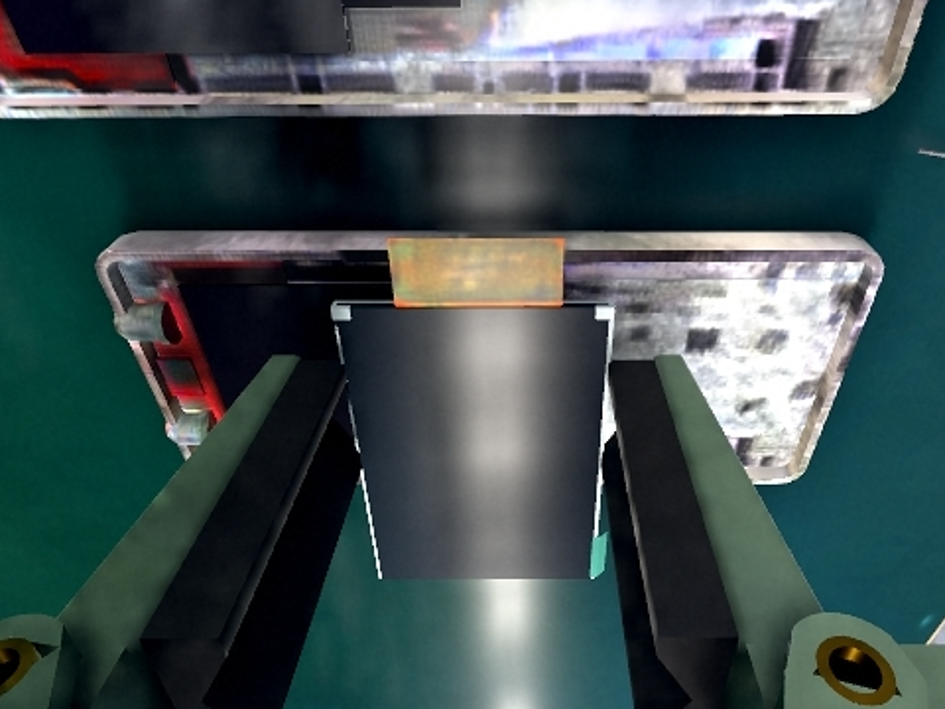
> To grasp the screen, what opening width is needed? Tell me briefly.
Probably around 42 mm.
